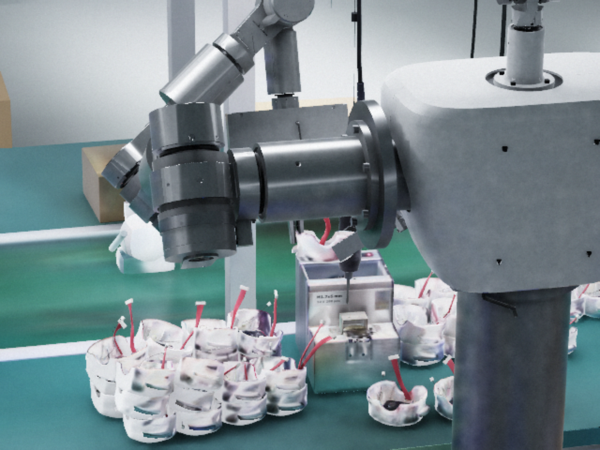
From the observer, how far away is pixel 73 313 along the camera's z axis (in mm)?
3539

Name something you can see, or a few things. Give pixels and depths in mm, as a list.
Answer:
- white housing [391,399]: 3239 mm

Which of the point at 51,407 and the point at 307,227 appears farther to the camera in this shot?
the point at 307,227

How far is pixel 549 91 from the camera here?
8.450ft

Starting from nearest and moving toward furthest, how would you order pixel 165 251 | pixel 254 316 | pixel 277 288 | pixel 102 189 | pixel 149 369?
1. pixel 165 251
2. pixel 149 369
3. pixel 254 316
4. pixel 277 288
5. pixel 102 189

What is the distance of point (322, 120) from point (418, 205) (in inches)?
19.38

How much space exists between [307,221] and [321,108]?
86.3 centimetres

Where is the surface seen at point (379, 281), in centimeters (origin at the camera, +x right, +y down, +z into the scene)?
(11.7, 8.4, 328.4)

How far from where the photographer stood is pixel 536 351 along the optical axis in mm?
2676

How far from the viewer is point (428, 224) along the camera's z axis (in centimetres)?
257.6

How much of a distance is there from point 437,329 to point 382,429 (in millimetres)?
236

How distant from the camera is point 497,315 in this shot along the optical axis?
2660mm

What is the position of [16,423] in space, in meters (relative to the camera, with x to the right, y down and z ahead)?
(-0.405, 0.283, 3.188)

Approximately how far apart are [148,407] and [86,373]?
26.0cm

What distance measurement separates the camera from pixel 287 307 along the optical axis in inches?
140.53

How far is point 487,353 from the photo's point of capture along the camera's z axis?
2.684 meters

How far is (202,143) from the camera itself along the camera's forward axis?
2.541 meters

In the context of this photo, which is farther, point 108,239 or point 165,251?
point 108,239
